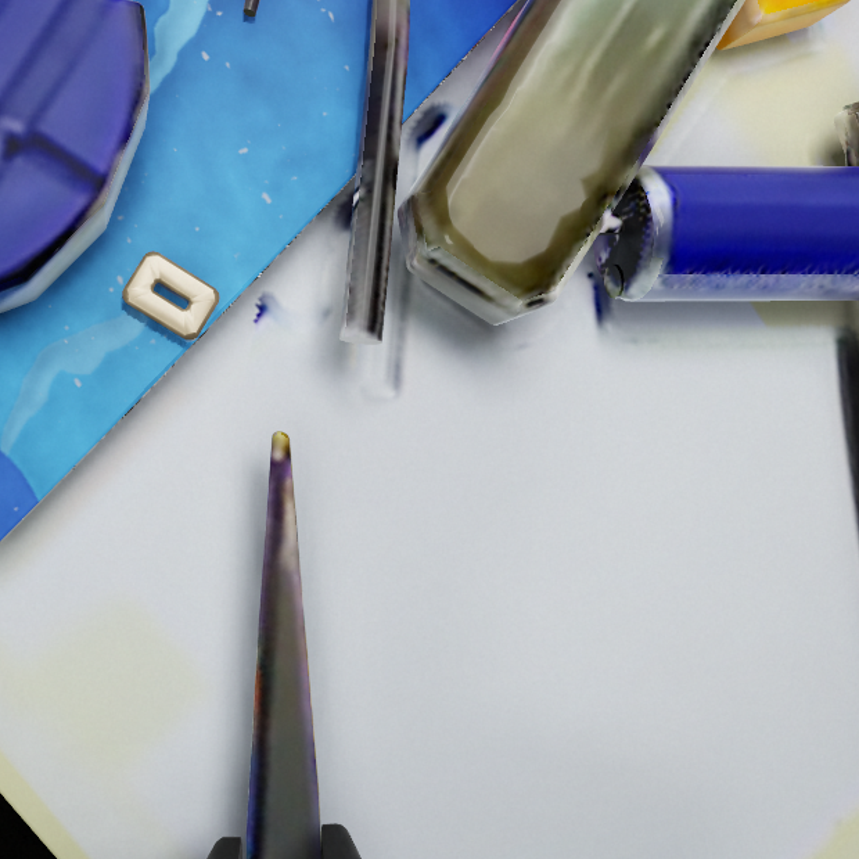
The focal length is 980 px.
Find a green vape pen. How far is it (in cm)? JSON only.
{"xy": [496, 200], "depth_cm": 13.7}
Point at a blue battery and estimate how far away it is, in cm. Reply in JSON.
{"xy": [692, 252], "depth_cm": 14.4}
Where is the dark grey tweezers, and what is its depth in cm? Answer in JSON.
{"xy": [293, 815], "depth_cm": 13.5}
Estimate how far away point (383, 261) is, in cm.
13.9
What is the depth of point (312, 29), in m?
0.14
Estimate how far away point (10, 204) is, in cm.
12.0
